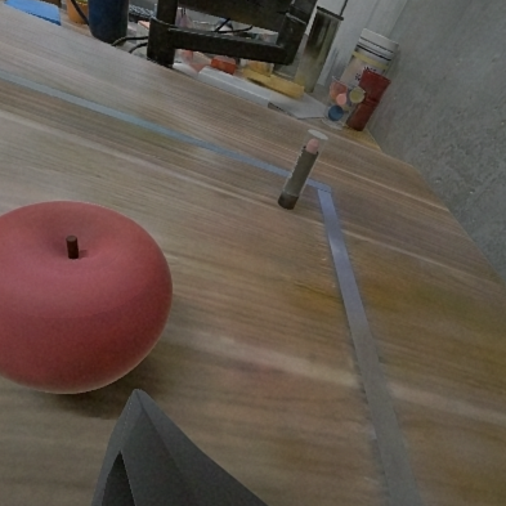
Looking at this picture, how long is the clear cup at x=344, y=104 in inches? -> I'd put the clear cup at x=344, y=104 at 4.7in.
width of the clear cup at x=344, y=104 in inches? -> That'd be about 2.8in.
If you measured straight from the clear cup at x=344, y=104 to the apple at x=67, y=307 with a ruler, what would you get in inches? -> Straight line: 32.3in.
